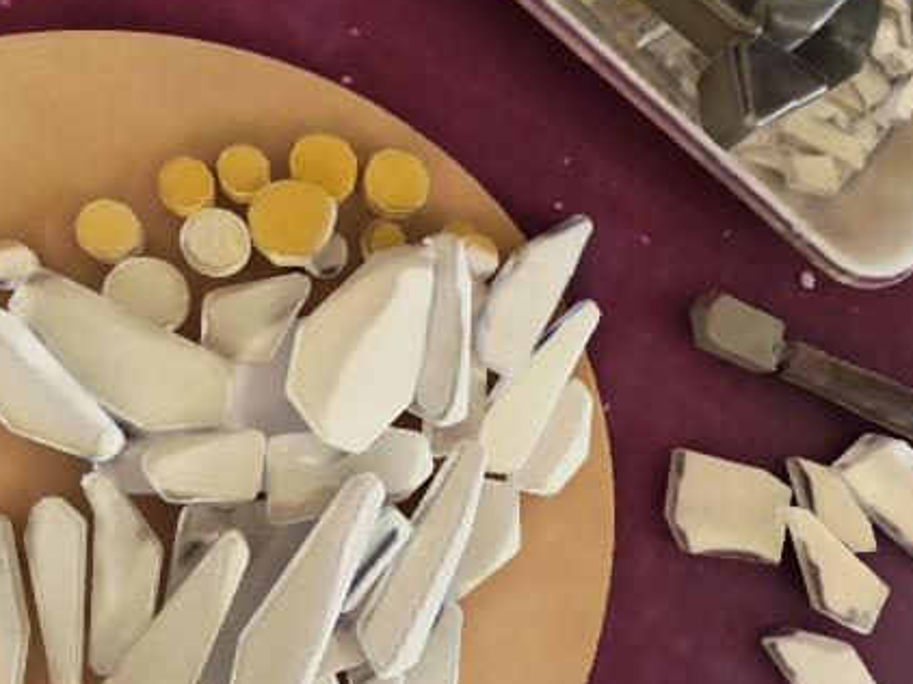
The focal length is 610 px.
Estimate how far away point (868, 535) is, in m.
0.171
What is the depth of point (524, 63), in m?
0.164
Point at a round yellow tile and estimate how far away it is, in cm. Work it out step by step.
Location: (275, 208)
Opposite edges: (259, 188), (322, 251)
Size in the image = √((322 − 259)² + (251 − 188)²) = 89 px
True size ≈ 1.8 cm
Depth = focal length × true size / size in the image = 610 × 1.8 / 89 = 12.3 cm
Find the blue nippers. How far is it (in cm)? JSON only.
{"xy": [753, 44], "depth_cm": 14.7}
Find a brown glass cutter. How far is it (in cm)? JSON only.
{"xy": [790, 360], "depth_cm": 16.3}
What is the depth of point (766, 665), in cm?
16.4
